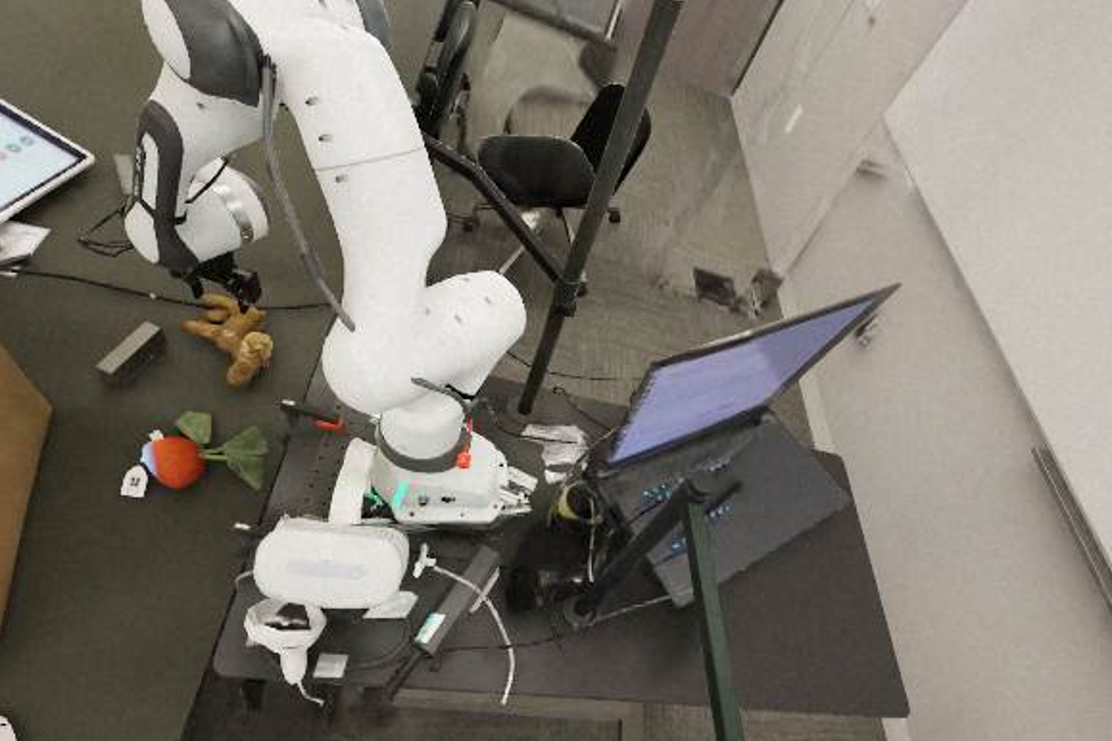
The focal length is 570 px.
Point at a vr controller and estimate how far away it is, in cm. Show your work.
Pixel: (294, 621)
Opposite edges: (246, 620), (308, 646)
Apparent size = √((308 − 246)² + (646 − 620)²) = 67 px
True size ≈ 8.8 cm
Depth = focal length × true size ÷ apparent size = 570 × 8.8 ÷ 67 = 74.9 cm
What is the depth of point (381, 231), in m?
0.554
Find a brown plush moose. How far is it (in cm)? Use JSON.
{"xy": [246, 344], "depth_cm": 110.2}
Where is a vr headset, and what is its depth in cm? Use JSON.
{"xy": [337, 549], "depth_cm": 66.0}
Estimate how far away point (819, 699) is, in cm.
104.4
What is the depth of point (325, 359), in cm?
58.9
